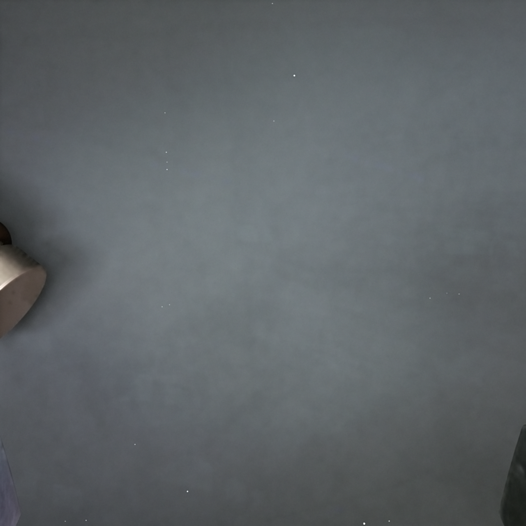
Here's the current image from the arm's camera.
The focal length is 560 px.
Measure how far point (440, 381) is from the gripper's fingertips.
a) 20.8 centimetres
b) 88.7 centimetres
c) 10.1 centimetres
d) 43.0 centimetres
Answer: a
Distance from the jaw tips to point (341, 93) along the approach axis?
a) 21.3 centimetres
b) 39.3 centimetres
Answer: a
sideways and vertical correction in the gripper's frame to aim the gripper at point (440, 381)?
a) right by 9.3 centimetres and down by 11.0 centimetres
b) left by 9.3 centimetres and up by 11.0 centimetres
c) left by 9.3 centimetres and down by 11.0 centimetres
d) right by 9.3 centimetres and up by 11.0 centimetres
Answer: a
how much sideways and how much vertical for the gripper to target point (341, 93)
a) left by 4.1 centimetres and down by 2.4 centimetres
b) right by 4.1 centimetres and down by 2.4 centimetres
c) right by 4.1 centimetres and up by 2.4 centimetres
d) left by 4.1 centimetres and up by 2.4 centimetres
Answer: c
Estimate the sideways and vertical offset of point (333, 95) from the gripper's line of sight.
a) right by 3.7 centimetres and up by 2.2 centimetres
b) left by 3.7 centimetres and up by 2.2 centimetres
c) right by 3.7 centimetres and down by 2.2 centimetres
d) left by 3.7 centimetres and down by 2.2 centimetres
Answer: a
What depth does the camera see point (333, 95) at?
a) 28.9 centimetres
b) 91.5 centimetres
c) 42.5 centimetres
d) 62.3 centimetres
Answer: a
